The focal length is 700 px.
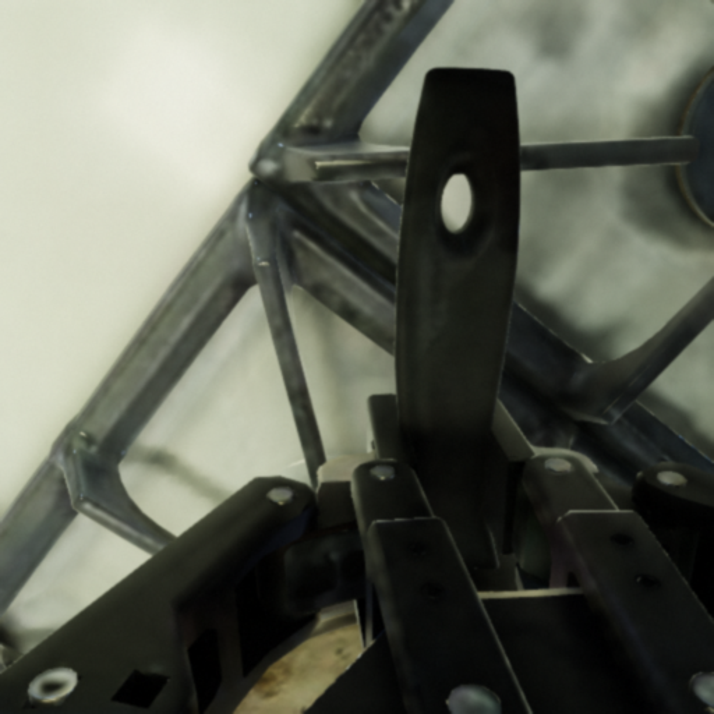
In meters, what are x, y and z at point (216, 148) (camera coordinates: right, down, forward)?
(-0.043, -0.063, 0.214)

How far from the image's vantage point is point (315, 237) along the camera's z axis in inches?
8.56

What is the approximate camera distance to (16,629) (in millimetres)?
282

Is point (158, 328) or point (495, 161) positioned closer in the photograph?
point (495, 161)

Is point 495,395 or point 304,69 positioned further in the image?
point 304,69

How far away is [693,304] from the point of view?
0.21m

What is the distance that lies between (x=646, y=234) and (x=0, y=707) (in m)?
0.25

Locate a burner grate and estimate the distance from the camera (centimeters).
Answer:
(328,170), 18.9 centimeters

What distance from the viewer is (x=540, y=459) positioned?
0.424 ft

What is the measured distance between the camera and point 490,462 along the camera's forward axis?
0.15m

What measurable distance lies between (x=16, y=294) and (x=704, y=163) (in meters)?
0.23

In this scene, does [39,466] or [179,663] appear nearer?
[179,663]

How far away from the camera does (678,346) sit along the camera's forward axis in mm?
213

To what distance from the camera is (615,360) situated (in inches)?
8.94

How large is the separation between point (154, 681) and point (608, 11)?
24.0cm

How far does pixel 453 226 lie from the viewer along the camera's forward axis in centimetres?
25.5

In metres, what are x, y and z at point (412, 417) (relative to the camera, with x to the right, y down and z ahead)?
(0.011, 0.013, 0.146)

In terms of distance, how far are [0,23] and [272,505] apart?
16.9 cm
